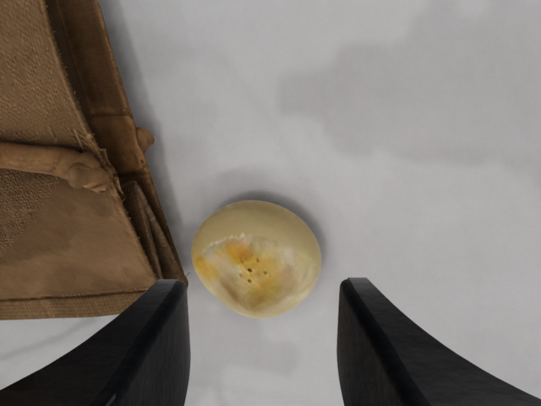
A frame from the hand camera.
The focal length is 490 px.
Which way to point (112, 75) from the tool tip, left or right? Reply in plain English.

Horizontally, point (112, 75) is offset from the gripper to the left.

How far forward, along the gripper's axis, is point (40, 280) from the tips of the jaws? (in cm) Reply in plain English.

Moving straight along its axis, the tool tip reaches the level of point (40, 280) after 18.5 centimeters.

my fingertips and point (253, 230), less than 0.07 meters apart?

No

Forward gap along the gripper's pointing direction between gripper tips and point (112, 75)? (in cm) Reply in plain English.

The axial distance from the jaws to point (112, 75) is 18.8 centimeters.

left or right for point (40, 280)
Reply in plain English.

Point (40, 280) lies to the gripper's left.

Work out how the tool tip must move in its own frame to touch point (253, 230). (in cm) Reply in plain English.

Using the gripper's own axes, the move from the fingertips to point (253, 230) is 0.8 centimeters left, 4.0 centimeters down and 15.5 centimeters forward.

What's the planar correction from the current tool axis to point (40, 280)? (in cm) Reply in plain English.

The sideways and vertical offset from the gripper's axis to point (40, 280) is 14.6 centimeters left and 8.7 centimeters down.

